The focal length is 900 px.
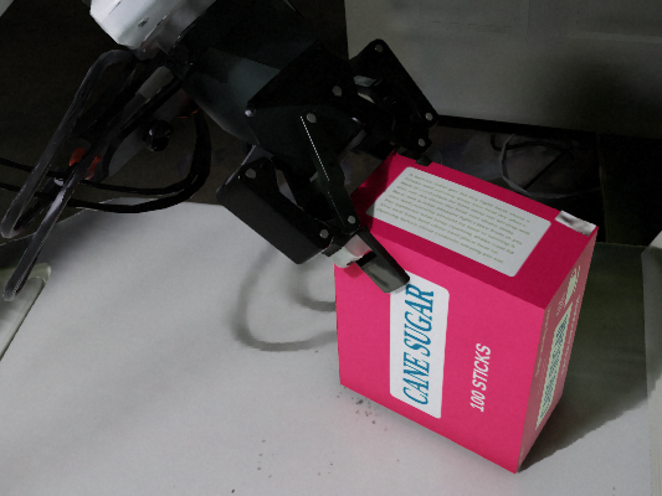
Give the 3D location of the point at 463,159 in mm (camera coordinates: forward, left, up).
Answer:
(2175, -321, 215)

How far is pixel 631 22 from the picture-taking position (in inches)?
66.85

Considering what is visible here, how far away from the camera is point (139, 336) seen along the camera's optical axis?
2.037 feet

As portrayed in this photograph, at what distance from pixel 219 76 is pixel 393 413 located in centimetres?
24.1

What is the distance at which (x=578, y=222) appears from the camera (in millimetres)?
460

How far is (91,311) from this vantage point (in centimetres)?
63.9

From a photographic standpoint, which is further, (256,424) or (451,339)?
(256,424)

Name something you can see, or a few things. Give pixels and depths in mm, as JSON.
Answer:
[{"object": "pink box", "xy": [497, 274], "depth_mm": 438}]

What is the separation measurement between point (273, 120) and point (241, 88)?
2.4 cm

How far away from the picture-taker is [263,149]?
453 mm

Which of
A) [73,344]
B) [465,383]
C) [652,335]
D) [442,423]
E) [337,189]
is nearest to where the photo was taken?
[337,189]

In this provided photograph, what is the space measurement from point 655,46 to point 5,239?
1.481m

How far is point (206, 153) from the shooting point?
58.3 cm

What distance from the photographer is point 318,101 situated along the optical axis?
1.550 feet

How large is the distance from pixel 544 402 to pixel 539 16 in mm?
1374

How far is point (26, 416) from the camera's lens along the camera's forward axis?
1.896ft

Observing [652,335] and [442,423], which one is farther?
[652,335]

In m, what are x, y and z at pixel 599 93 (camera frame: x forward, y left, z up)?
(1.824, -0.541, 0.312)
